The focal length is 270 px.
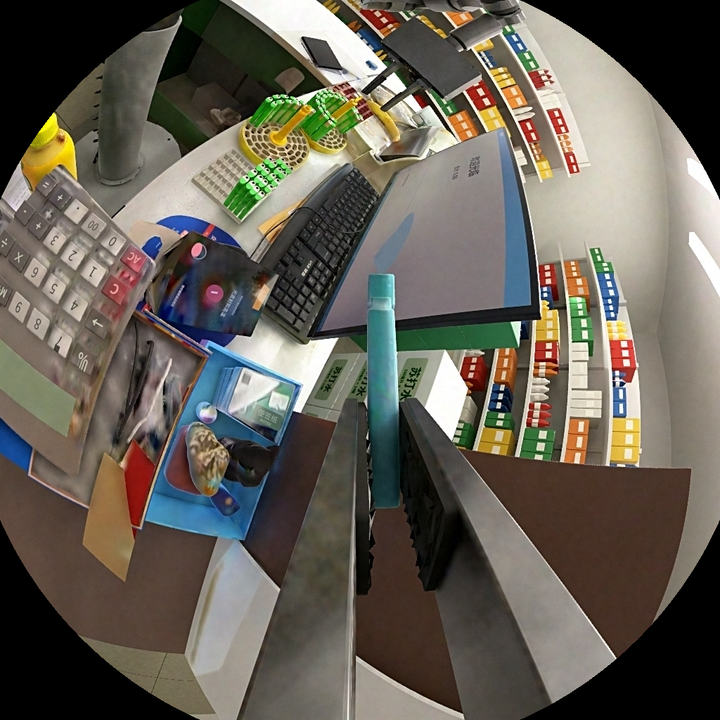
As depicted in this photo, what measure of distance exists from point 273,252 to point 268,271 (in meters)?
0.127

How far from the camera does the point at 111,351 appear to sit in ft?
0.440

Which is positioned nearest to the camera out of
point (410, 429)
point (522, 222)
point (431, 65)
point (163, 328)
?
point (410, 429)

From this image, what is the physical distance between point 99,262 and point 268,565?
0.346 metres

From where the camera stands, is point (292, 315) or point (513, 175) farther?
point (292, 315)

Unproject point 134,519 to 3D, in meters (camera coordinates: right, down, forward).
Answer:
(-0.188, 0.133, 0.142)

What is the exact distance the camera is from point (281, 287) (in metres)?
0.418

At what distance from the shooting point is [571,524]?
11.2 cm

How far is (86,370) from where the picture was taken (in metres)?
0.119

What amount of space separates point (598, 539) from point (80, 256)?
0.391 m

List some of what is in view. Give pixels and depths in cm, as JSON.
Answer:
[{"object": "computer monitor", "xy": [448, 259], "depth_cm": 25.9}, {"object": "black carton", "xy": [204, 274], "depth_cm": 26.2}, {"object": "teal bar", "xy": [389, 444], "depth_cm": 7.3}, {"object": "rectangular box", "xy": [262, 411], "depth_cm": 30.4}, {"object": "calculator", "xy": [57, 311], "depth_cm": 10.0}]

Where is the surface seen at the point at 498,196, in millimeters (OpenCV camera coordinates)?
(166, -196, 255)

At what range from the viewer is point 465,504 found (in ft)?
0.107

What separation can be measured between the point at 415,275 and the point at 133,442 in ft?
1.032

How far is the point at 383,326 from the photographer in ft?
0.281

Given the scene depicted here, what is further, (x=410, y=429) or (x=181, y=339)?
(x=181, y=339)

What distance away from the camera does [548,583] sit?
1.6 centimetres

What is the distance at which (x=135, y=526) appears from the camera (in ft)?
0.460
